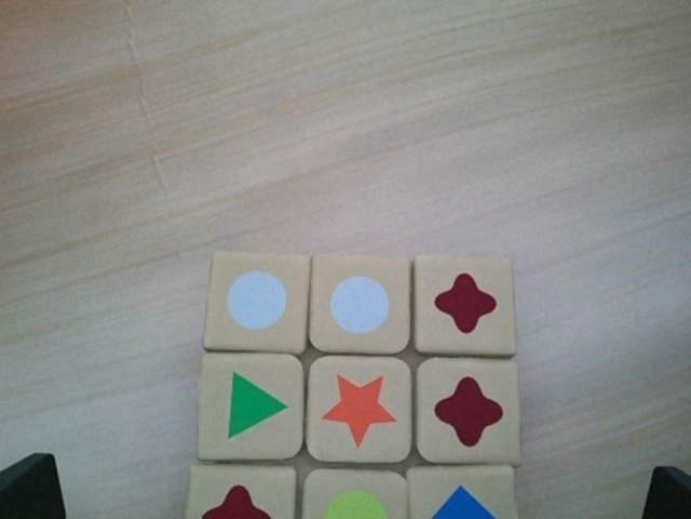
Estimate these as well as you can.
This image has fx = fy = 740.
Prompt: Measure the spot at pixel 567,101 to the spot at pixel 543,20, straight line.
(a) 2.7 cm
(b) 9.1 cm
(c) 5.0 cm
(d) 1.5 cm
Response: (a)

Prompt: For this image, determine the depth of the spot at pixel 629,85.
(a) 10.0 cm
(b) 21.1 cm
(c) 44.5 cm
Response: (b)

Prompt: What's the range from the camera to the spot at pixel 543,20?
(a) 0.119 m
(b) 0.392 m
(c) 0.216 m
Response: (c)

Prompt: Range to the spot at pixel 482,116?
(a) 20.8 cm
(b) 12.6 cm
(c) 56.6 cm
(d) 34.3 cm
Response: (a)

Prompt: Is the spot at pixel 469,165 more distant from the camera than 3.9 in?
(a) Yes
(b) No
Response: (a)

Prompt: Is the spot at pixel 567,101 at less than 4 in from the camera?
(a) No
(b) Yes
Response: (a)

